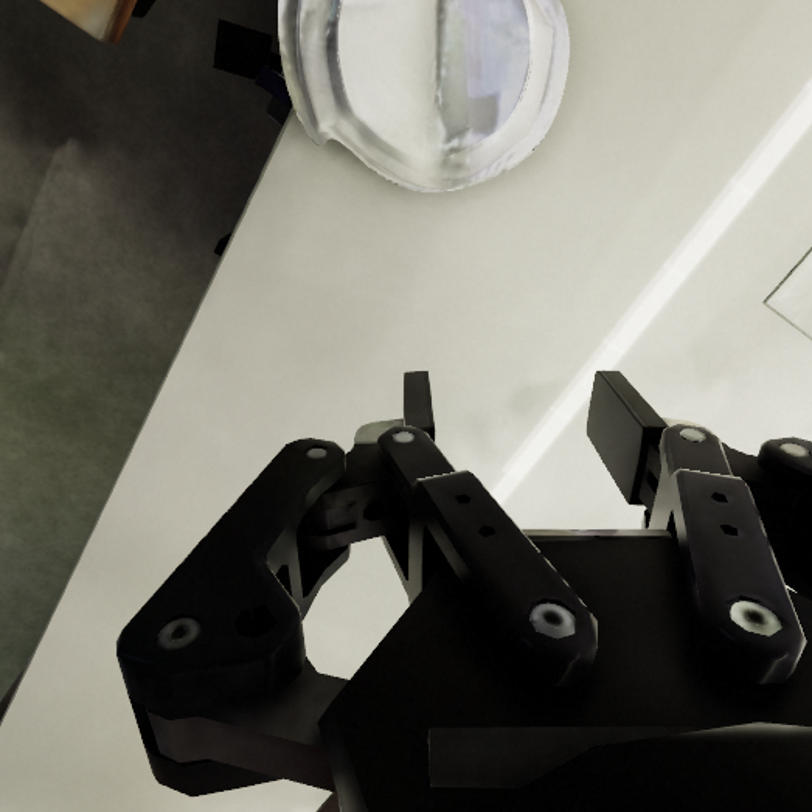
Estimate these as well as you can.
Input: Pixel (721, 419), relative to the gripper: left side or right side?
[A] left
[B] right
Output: [B]
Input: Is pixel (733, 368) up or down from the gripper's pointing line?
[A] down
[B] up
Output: [A]
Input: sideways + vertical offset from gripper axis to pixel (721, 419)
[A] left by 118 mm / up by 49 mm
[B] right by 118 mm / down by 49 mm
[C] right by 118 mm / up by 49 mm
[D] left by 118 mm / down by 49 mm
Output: [B]
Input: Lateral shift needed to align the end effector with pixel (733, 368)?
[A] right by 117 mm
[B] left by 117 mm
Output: [A]
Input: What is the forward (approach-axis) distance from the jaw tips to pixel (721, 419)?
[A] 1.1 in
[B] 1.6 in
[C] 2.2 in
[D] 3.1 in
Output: [D]
